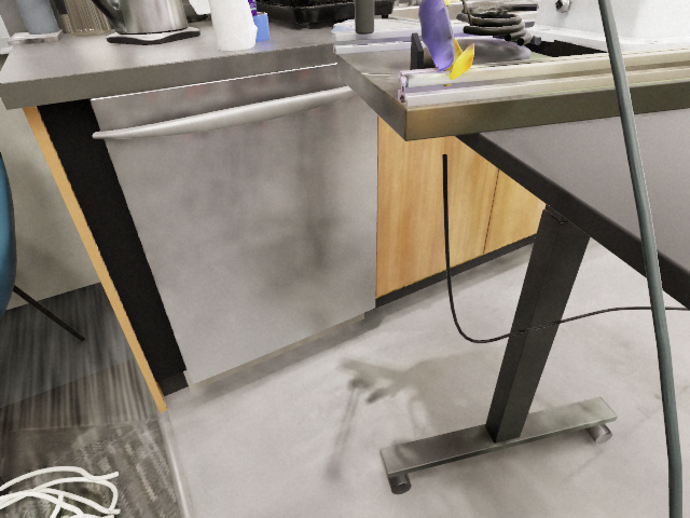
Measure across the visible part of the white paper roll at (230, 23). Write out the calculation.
Actual span ≈ 7.9 cm
Edge pixels: (213, 27), (253, 20)
Span in pixels = sqrt((253 - 213)^2 + (27 - 20)^2) = 41 px
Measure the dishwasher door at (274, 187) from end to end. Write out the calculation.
Actual span ≈ 56.9 cm
Edge pixels: (141, 241), (377, 146)
Span in pixels = sqrt((377 - 141)^2 + (241 - 146)^2) = 254 px
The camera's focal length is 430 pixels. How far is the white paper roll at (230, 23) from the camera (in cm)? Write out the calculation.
Depth = focal length * actual span / span in pixels = 430 * 7.9 / 41 = 82.9 cm
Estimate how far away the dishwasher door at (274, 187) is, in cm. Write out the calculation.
Depth = focal length * actual span / span in pixels = 430 * 56.9 / 254 = 96.3 cm
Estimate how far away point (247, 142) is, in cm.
87.5
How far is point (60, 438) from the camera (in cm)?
112.0
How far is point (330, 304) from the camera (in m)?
1.230
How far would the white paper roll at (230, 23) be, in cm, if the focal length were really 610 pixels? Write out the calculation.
Depth = focal length * actual span / span in pixels = 610 * 7.9 / 41 = 117.5 cm
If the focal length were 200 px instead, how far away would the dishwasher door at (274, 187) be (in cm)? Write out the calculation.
Depth = focal length * actual span / span in pixels = 200 * 56.9 / 254 = 44.8 cm
